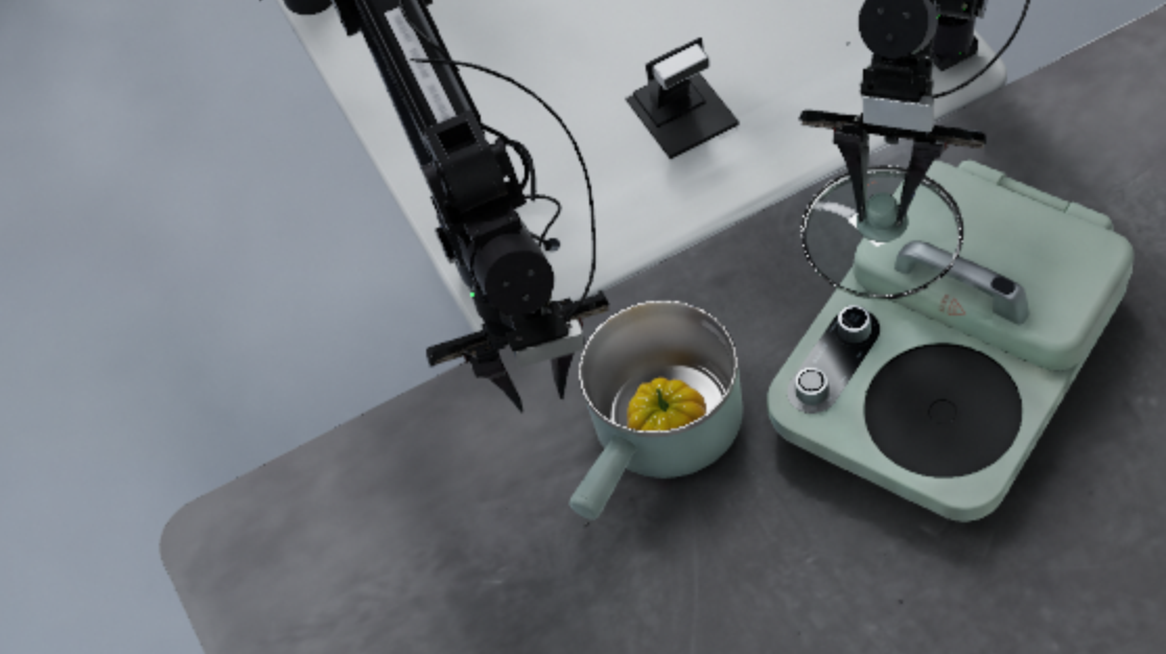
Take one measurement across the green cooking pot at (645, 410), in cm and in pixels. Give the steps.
True size: about 16.0 cm
Opposite edges: (587, 407), (741, 417)
Size in the image = sqrt((741 - 587)^2 + (417 - 407)^2) = 154 px
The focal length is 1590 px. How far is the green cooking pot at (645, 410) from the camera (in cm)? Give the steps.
Distance from the camera = focal length * true size / size in the image = 1590 * 16.0 / 154 = 165.2 cm
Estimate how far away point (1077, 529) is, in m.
1.570
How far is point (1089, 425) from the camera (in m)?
1.626
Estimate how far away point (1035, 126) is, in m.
1.822
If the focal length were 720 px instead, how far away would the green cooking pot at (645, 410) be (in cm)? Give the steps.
Distance from the camera = focal length * true size / size in the image = 720 * 16.0 / 154 = 74.8 cm
